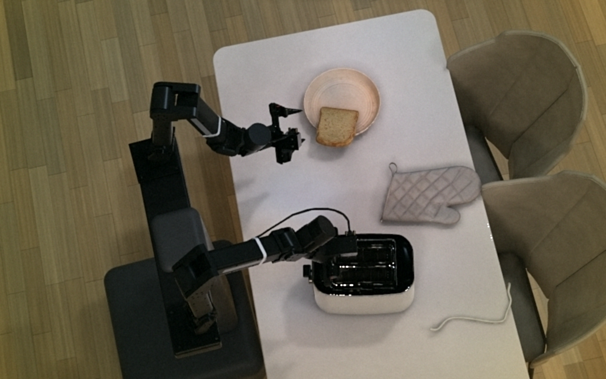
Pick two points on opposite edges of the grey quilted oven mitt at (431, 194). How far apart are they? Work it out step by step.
True span ≈ 25.7 cm
Endpoints: (387, 192), (477, 197)
Apparent span = sqrt((477 - 387)^2 + (197 - 192)^2) = 90 px
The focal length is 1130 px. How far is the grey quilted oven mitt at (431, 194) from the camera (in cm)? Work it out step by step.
Distance from the camera = focal length * true span / apparent span = 1130 * 25.7 / 90 = 322.7 cm
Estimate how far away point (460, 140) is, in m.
3.316
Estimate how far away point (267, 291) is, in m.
3.183
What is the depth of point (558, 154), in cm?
318.9
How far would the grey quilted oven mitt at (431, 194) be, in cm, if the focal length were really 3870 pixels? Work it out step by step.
Distance from the camera = focal length * true span / apparent span = 3870 * 25.7 / 90 = 1105.1 cm
